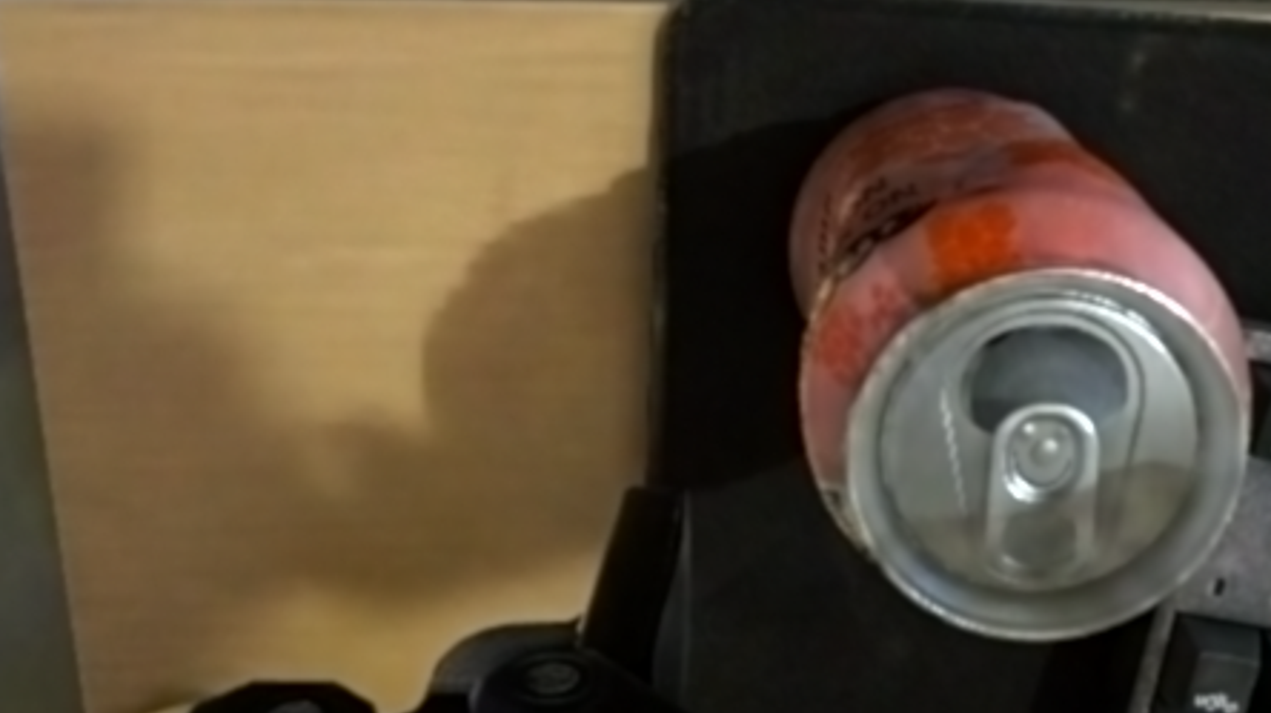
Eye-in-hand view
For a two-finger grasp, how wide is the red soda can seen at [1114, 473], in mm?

I'd put it at 62 mm.

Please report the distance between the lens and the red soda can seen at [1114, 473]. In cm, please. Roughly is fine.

That's 20 cm.

